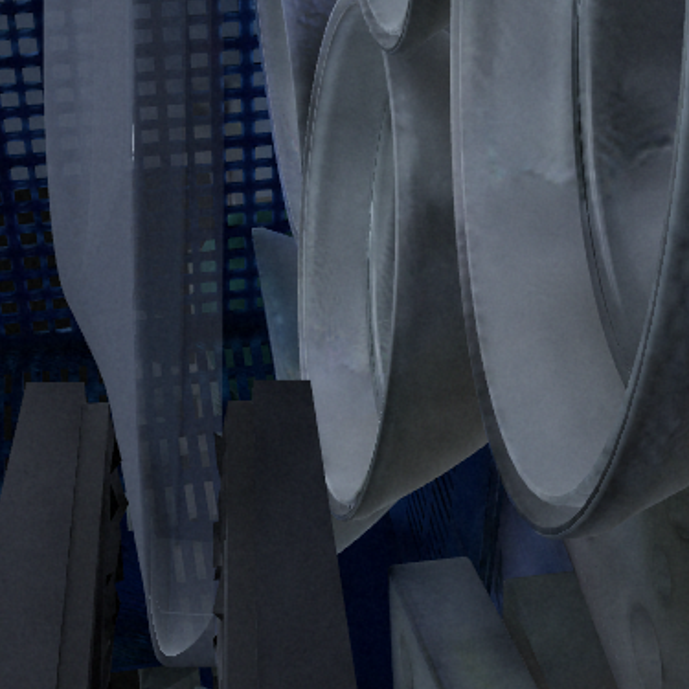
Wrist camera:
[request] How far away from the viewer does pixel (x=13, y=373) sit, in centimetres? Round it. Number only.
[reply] 110
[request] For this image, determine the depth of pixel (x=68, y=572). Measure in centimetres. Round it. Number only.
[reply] 11
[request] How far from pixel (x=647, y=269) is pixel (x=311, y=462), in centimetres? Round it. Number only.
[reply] 11
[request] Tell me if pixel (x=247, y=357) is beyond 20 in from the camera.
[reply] yes
